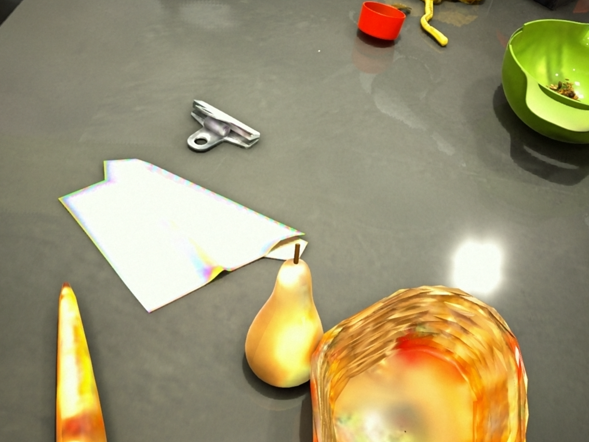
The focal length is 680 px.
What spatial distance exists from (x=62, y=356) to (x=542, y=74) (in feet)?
2.341

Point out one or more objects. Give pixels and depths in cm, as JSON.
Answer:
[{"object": "silver clip", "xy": [221, 125], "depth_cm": 75.8}, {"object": "white folded napkin", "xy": [128, 226], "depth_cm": 65.9}, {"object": "orange-red measuring cup", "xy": [379, 21], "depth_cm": 92.1}, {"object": "orange carrot", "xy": [76, 423], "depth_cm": 48.2}, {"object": "yellow pear-shaped produce", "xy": [292, 343], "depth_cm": 53.1}]

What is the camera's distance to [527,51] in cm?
89.8

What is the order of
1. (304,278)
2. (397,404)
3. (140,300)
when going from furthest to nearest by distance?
(140,300), (397,404), (304,278)

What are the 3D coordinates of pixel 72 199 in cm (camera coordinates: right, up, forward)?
(-22.0, 2.1, 67.3)

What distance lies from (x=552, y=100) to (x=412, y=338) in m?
0.340

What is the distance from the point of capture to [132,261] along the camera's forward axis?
24.85 inches

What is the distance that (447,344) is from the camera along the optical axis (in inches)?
23.70

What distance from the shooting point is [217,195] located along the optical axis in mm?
697

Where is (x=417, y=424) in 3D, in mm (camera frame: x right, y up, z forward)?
(100, -166, 553)

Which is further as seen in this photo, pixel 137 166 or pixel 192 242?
pixel 137 166

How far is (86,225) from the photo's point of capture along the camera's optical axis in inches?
25.72

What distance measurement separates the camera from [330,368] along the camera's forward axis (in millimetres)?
553

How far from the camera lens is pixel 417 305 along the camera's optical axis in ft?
1.943

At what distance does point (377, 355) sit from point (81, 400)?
246mm

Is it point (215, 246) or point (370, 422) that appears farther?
point (215, 246)

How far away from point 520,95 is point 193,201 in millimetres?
410

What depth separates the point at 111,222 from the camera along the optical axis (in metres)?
0.659
